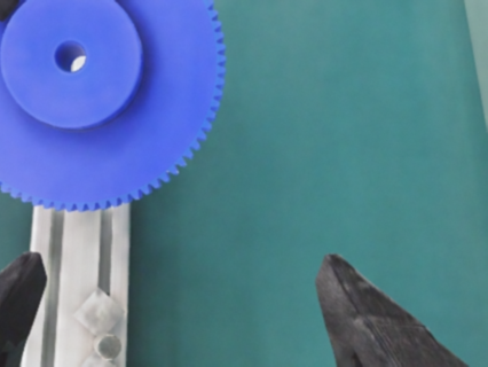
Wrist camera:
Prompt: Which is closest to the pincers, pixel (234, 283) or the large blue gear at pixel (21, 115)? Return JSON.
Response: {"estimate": "large blue gear"}

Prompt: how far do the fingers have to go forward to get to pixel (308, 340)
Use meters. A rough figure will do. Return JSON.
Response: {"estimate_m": 0.11}

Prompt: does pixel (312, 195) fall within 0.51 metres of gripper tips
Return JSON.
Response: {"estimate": true}

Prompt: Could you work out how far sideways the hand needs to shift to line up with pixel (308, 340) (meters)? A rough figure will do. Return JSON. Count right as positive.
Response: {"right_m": 0.09}

